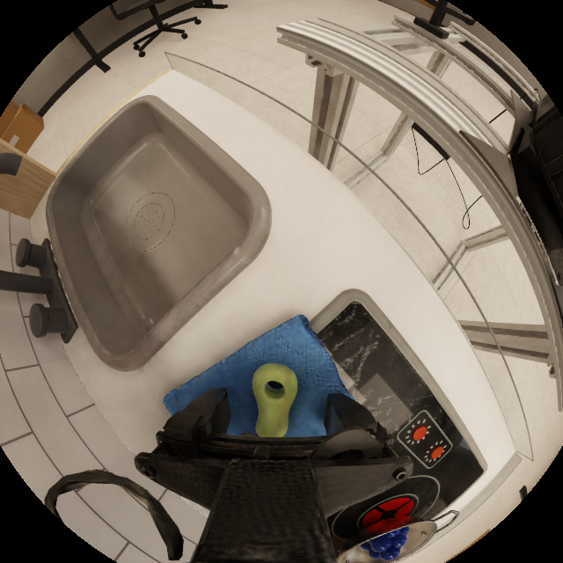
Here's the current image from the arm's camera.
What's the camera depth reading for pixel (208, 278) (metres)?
0.128 metres.

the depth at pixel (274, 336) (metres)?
0.119 metres.

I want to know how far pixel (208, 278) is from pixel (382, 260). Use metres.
0.108 metres.

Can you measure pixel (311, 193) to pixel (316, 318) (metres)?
0.080 metres.

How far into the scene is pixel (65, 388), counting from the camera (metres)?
0.109 metres.

